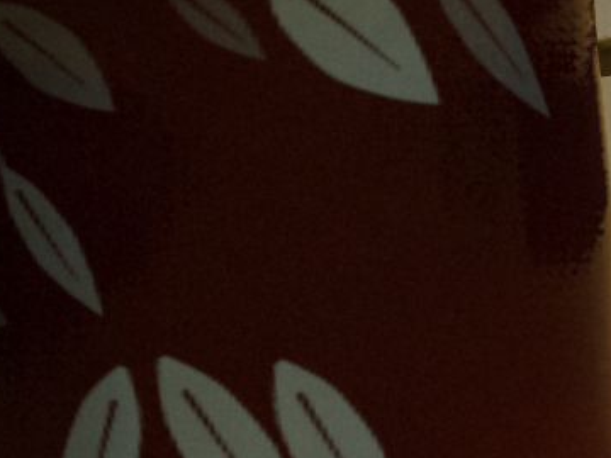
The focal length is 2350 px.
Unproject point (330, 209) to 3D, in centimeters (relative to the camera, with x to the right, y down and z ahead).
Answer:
(0.2, -0.2, 23.8)

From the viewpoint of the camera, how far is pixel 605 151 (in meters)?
0.27

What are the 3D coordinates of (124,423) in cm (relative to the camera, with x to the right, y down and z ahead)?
(-1.9, 2.0, 24.4)

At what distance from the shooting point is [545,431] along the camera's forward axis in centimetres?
25.5

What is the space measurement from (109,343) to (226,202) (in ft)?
0.06

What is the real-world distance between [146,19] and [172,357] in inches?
1.36

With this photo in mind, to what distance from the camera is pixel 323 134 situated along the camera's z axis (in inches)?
9.33

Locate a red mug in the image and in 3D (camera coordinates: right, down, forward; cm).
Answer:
(358, 206), at (0.5, -0.2, 23.9)

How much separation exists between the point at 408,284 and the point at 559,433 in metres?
0.03

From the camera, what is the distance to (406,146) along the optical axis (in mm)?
240

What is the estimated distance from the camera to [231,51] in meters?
0.23

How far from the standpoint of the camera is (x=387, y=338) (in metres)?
0.24

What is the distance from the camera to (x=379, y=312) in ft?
0.79

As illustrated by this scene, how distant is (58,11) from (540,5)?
0.171ft

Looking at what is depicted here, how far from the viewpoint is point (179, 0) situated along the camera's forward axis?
232 millimetres
